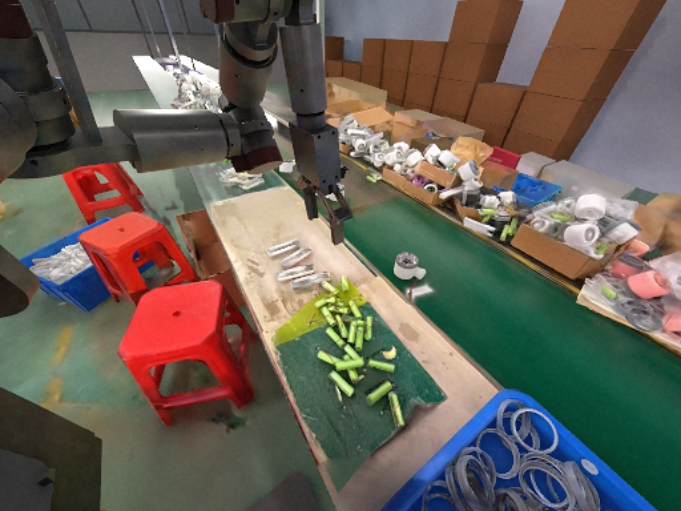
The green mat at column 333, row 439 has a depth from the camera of 41 cm.
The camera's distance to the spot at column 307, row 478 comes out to 92 cm.
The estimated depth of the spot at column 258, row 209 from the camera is 94 cm.
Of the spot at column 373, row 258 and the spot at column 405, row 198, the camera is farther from the spot at column 405, row 198.
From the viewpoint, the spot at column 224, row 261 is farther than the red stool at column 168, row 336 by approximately 92 cm.
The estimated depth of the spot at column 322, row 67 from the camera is 32 cm.
